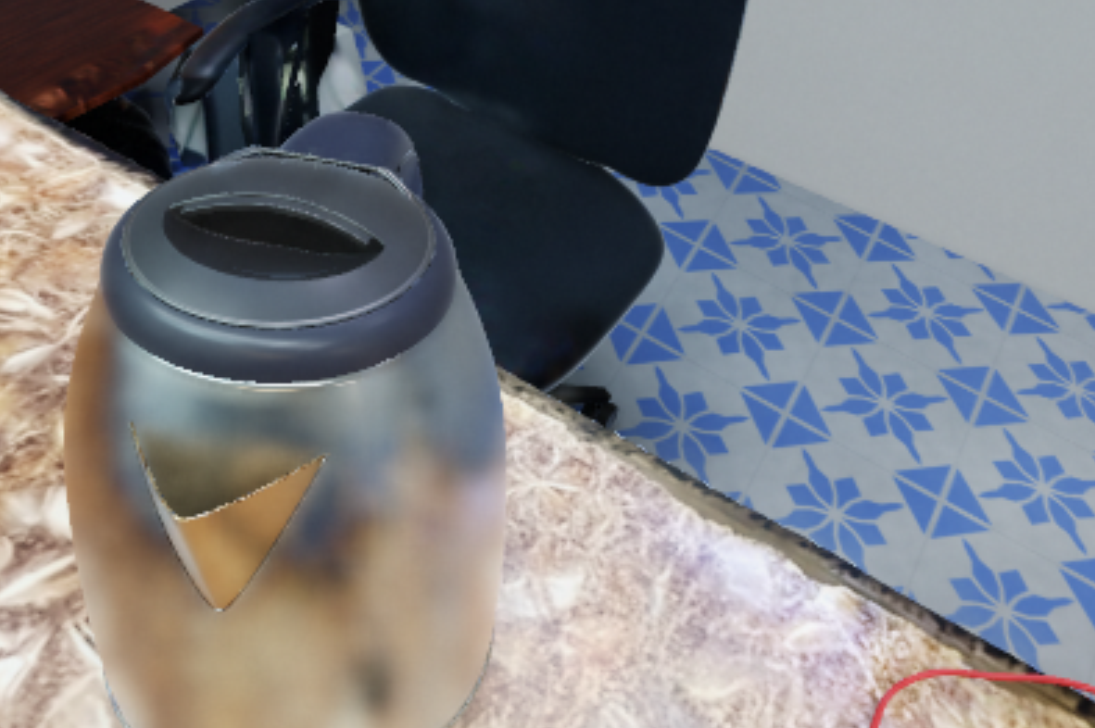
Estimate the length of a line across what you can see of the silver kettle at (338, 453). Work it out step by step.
Physical size ≈ 13.2 cm
Endpoints: (66, 507), (505, 420)
Size in pixels = √((505 - 66)² + (507 - 420)²) = 448 px
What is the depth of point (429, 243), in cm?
29.3
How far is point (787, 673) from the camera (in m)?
0.43
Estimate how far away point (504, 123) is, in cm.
145.4
